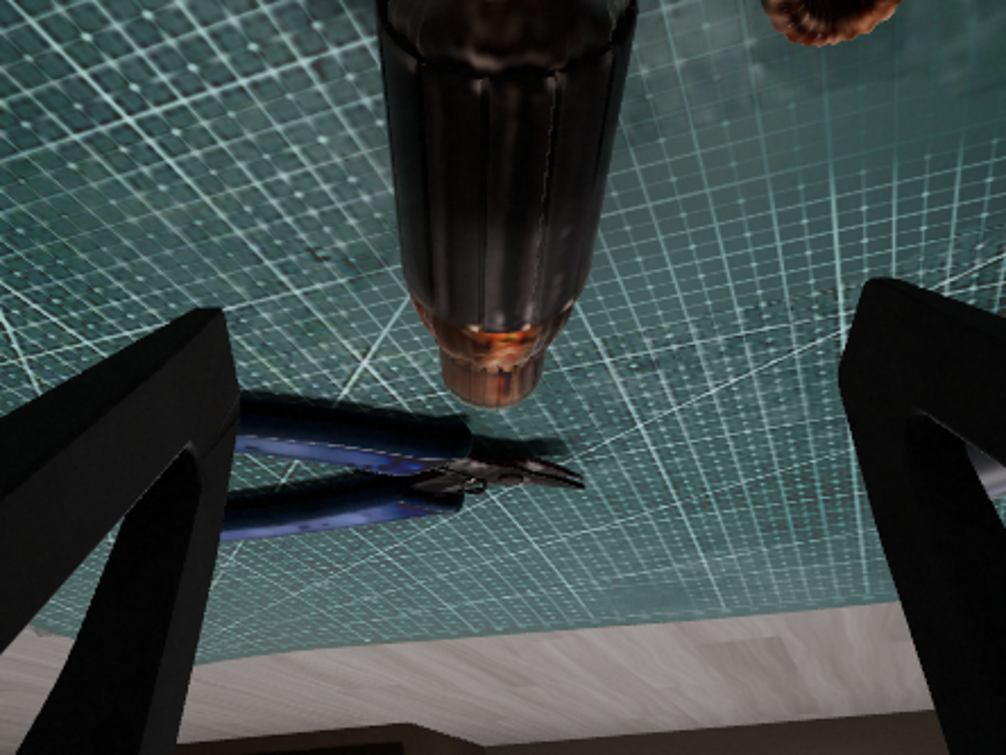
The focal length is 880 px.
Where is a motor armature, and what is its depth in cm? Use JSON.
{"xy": [508, 130], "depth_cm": 9.4}
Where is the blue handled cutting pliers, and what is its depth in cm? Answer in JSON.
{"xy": [257, 429], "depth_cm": 20.0}
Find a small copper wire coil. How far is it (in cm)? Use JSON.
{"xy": [868, 7], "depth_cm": 11.0}
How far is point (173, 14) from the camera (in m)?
0.12
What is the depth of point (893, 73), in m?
0.13
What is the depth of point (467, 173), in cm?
10.1
